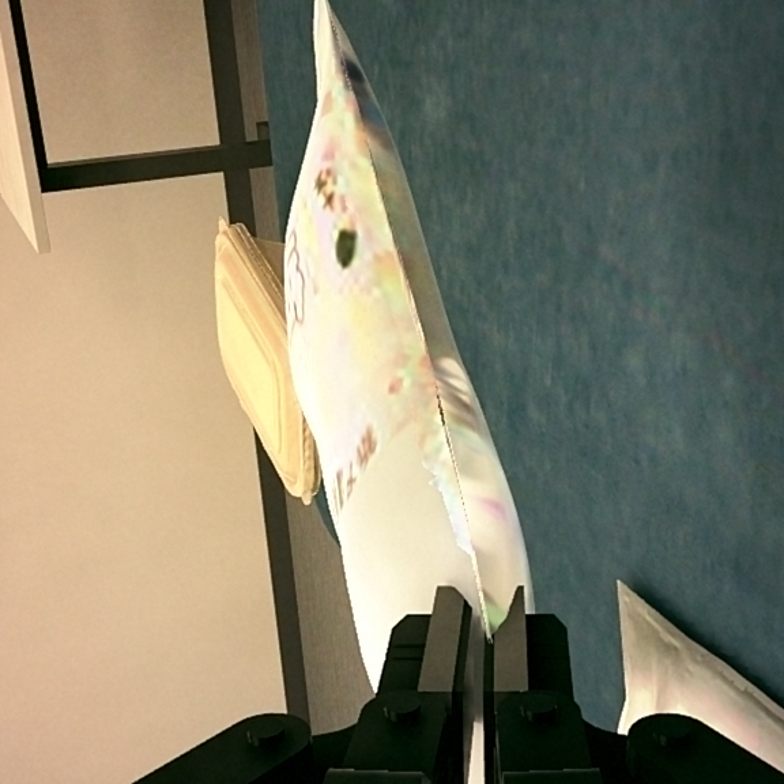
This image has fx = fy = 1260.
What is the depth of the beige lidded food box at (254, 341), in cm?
86.5
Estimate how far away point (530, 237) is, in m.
0.588
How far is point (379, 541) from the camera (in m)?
0.239
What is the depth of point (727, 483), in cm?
47.8
